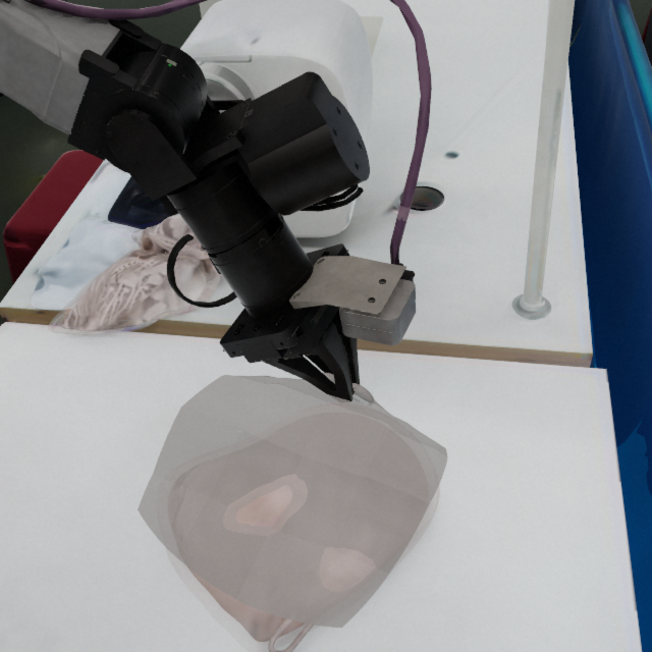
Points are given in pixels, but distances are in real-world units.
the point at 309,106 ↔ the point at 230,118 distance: 6.2 cm
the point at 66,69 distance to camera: 44.0 cm
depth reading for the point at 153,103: 44.8 cm
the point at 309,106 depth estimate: 45.7 cm
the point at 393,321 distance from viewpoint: 49.6 cm
